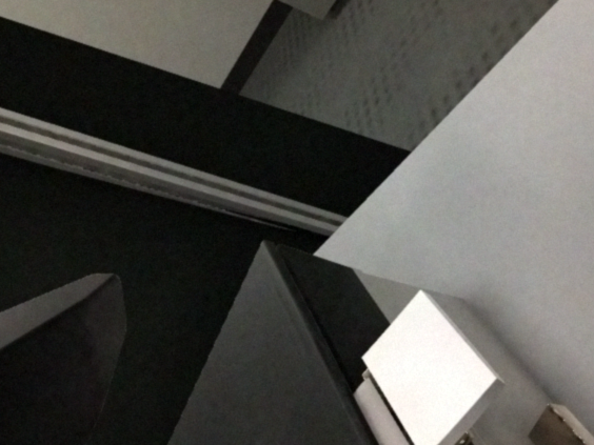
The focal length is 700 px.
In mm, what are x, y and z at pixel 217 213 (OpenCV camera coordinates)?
(-73, -9, 639)

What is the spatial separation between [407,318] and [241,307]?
0.373 feet

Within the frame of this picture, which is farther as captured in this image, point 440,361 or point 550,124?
point 550,124

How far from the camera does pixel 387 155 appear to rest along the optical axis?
0.805m

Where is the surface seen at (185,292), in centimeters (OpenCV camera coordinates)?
(-9.2, 5.8, 57.7)

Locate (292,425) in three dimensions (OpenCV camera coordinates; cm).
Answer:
(-0.2, 7.2, 24.5)

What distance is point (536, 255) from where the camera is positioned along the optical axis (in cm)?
32.7

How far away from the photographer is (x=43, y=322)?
0.087m

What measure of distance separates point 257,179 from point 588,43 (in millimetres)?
397

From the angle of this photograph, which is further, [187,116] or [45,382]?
[187,116]

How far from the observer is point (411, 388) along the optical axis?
0.672 feet

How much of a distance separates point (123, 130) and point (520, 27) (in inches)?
54.73

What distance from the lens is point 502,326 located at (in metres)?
0.334

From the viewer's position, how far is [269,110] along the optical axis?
0.748 metres

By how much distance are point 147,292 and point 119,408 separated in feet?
0.323

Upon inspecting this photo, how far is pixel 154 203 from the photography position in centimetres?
61.1

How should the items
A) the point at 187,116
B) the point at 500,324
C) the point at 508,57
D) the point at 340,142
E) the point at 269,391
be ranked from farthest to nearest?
the point at 340,142, the point at 187,116, the point at 508,57, the point at 500,324, the point at 269,391

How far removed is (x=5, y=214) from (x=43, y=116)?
108 mm

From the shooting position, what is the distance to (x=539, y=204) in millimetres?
334

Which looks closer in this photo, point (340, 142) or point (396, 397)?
point (396, 397)

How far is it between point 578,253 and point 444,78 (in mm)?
1768

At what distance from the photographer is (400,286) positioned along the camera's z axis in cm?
34.0

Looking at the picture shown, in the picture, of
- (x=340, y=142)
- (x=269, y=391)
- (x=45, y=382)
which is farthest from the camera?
(x=340, y=142)
